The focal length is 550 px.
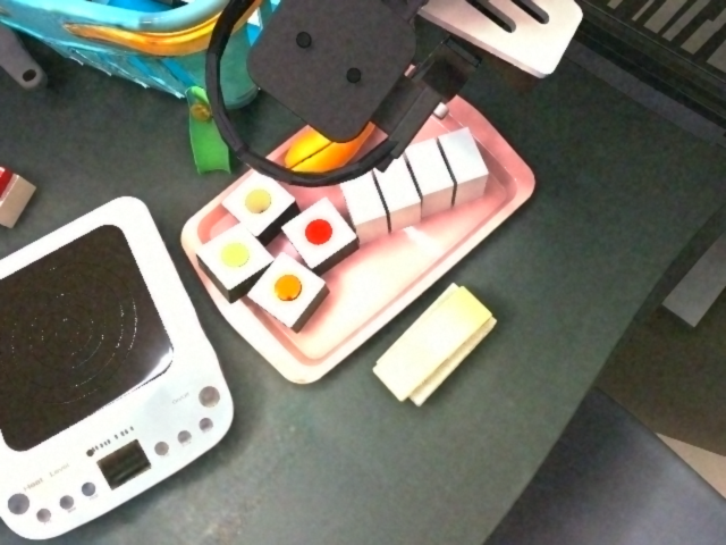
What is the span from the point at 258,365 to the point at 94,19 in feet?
0.731

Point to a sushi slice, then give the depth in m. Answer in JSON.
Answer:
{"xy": [246, 260], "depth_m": 0.354}

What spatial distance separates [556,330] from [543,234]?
66 millimetres

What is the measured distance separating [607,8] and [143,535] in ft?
1.566

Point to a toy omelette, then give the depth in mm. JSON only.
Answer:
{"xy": [435, 332], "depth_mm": 325}

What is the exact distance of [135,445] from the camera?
325 millimetres

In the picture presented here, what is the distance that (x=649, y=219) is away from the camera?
36.6cm

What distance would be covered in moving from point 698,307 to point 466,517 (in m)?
0.346

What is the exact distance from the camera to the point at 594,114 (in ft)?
1.293

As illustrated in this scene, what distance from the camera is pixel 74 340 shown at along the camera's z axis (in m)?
0.344

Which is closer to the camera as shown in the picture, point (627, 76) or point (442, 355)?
point (442, 355)

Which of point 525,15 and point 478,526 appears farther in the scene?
point 478,526

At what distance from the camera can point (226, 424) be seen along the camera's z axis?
1.079ft

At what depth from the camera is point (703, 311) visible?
520 mm

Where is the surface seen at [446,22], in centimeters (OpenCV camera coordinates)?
(3.5, -10.4, 22.8)

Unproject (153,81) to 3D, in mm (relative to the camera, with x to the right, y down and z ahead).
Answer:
(-154, -141, 401)

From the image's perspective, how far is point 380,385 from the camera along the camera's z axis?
35.0 centimetres

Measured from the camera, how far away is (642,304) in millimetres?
350

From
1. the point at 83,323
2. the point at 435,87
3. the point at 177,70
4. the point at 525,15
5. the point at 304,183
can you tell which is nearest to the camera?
the point at 304,183
